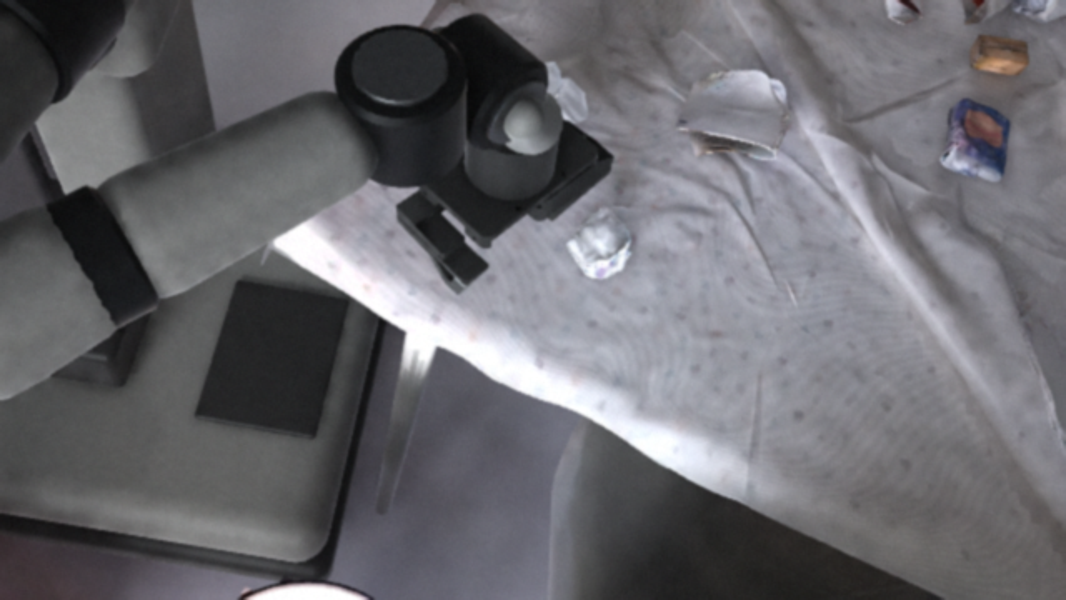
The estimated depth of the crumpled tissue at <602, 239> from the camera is 89 cm.
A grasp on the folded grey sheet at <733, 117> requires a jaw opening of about 10 cm.
